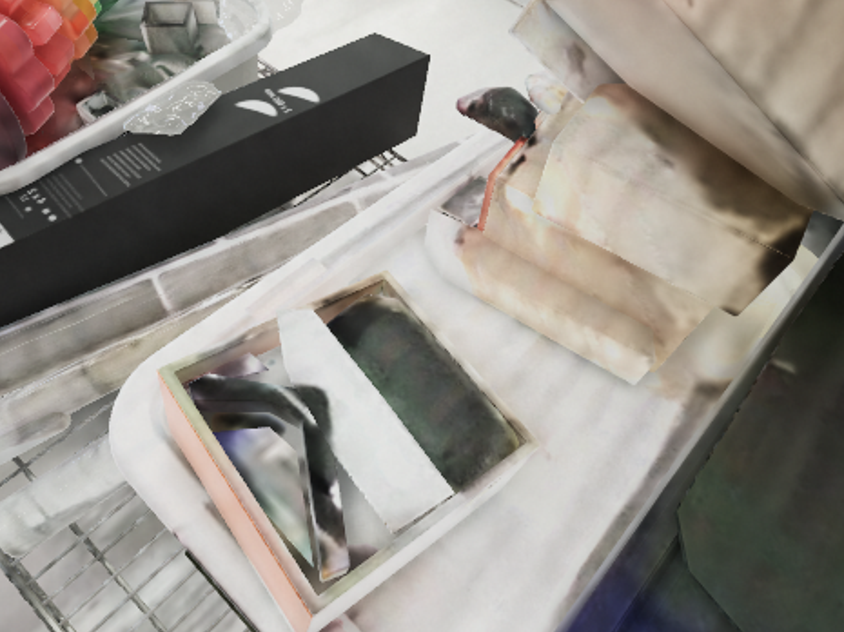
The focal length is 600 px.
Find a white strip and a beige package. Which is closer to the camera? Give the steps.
White strip: at (412, 483), depth ≈ 26.6 cm
Beige package: at (628, 264), depth ≈ 32.9 cm
Compare the depths: 26.6 < 32.9
Answer: white strip
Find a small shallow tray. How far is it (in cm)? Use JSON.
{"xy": [189, 427], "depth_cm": 26.5}
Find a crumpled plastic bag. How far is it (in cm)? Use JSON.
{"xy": [182, 102], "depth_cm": 50.4}
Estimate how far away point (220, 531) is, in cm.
29.6
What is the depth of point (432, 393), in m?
0.299
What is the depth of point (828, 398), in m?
0.291
